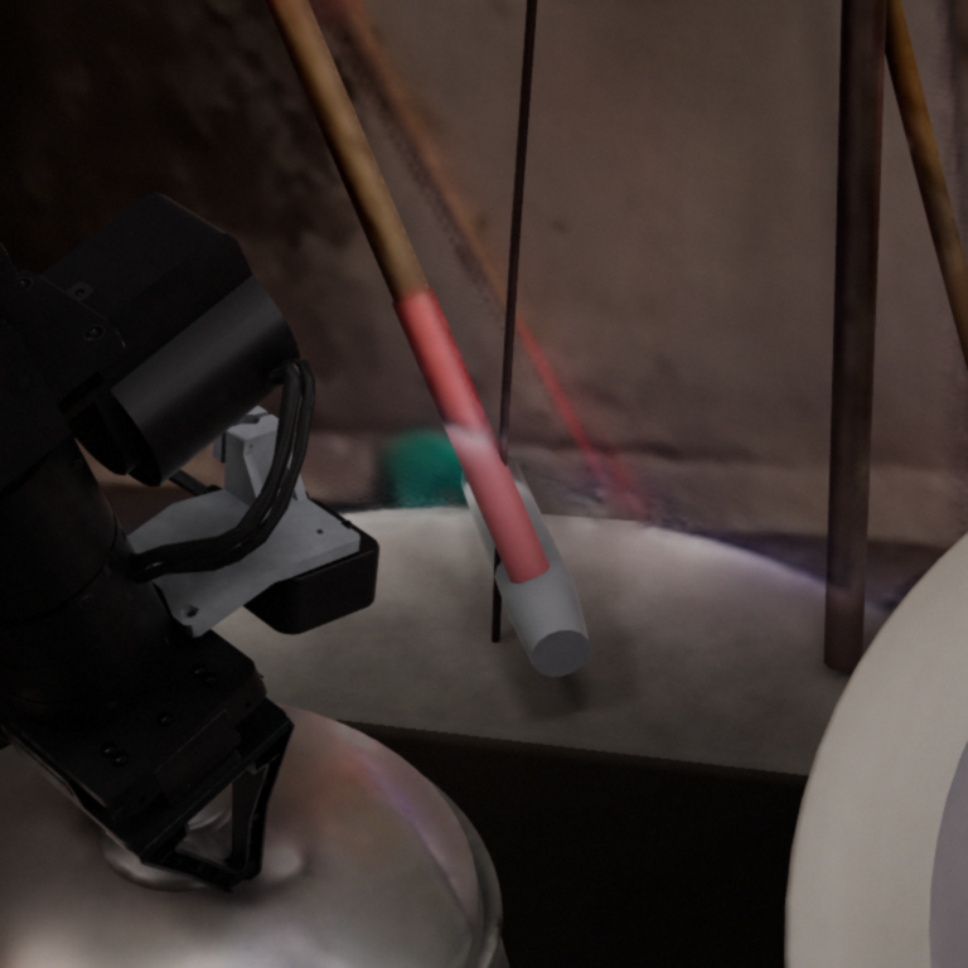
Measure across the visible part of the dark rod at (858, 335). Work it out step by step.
Actual size ≈ 2.1 cm
Opposite edges: (833, 335), (874, 336)
Apparent size = √((874 − 833)² + (336 − 335)²) = 41 px
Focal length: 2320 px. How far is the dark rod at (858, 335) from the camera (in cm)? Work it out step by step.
Distance = focal length × actual size / apparent size = 2320 × 2.1 / 41 = 118.8 cm
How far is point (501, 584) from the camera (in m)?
1.25
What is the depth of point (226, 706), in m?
0.73
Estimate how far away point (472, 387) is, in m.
1.22
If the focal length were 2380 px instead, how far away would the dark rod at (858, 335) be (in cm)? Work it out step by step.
Distance = focal length × actual size / apparent size = 2380 × 2.1 / 41 = 121.9 cm
